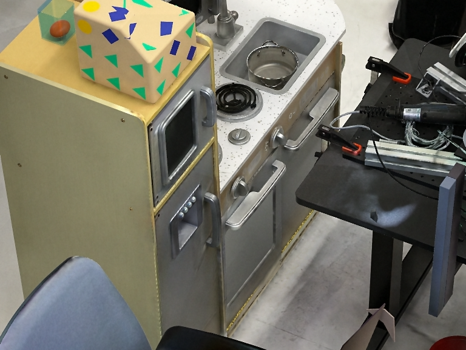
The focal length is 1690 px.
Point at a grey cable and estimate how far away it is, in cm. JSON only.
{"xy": [442, 140], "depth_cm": 372.6}
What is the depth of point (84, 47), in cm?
341.5
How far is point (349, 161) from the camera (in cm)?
372.8
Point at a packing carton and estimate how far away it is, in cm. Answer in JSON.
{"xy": [364, 336], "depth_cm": 347.3}
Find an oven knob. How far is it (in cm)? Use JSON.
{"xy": [241, 191], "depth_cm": 394.7}
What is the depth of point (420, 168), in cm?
367.0
